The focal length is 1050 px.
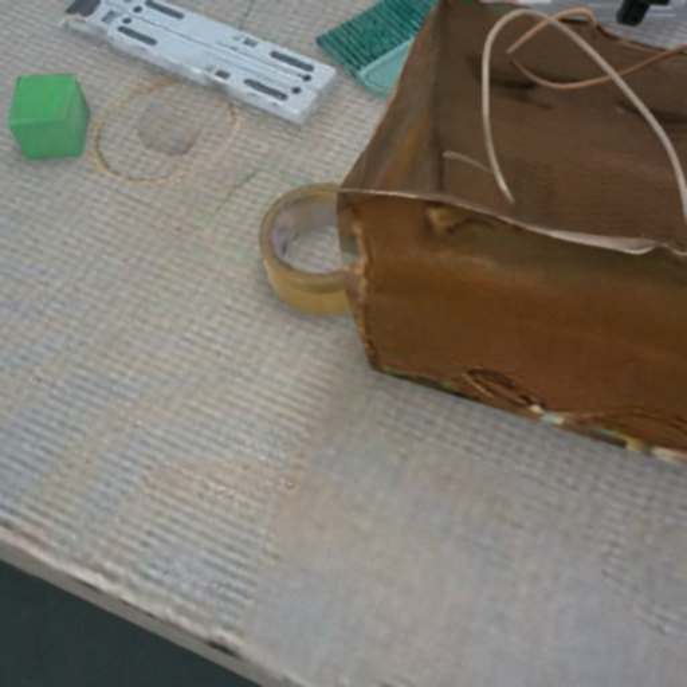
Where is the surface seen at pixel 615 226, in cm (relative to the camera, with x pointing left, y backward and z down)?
(-21.0, -81.2, -9.1)

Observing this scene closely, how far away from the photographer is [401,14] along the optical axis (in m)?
0.994

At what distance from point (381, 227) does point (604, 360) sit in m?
0.167

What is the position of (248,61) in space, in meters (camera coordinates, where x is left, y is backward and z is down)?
(0.087, -0.971, -0.261)

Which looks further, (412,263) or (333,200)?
(333,200)

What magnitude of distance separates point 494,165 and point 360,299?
0.182 meters

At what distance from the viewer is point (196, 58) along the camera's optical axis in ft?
3.207

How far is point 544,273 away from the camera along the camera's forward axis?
24.06 inches

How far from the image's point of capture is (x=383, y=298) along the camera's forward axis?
0.691 metres

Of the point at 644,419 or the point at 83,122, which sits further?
the point at 83,122

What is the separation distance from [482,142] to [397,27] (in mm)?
250

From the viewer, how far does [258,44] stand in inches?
38.57

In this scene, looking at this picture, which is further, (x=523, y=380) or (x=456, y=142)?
(x=456, y=142)

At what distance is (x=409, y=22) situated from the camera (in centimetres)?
98.8

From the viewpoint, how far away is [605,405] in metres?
0.718

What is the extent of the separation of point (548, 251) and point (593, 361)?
4.28 inches

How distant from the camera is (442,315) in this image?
2.250ft
